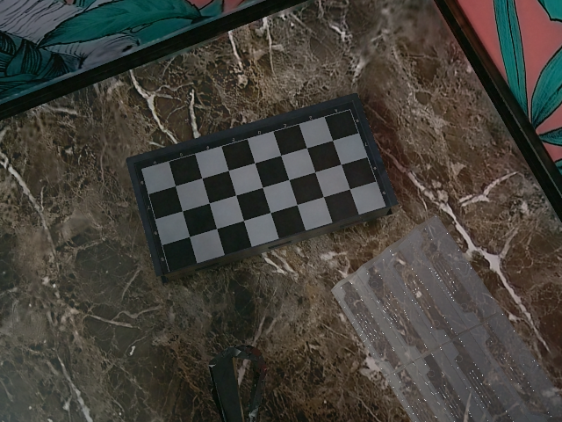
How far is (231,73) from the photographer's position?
0.72 meters

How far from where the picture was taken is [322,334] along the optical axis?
2.127ft

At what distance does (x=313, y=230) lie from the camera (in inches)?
25.22

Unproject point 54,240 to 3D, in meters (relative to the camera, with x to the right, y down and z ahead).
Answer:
(-0.233, 0.030, 0.673)

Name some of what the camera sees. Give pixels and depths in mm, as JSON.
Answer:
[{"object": "clear plastic rack", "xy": [412, 283], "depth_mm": 614}, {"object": "checkered chess box", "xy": [322, 177], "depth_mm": 653}]

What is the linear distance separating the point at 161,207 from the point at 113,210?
6.8 centimetres

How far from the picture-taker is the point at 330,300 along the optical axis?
0.66 metres

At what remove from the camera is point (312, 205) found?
64.5 cm

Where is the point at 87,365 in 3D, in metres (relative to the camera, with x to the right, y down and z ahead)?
(-0.189, 0.150, 0.640)

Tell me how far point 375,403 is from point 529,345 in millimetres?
163

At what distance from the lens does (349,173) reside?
654mm

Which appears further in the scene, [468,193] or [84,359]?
[468,193]

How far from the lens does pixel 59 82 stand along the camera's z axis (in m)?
0.78

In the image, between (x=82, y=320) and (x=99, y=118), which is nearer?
(x=82, y=320)

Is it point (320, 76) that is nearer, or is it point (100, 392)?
point (100, 392)

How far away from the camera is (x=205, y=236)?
2.086 ft

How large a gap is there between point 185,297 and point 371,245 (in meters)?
0.20

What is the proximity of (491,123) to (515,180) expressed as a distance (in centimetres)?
6.8
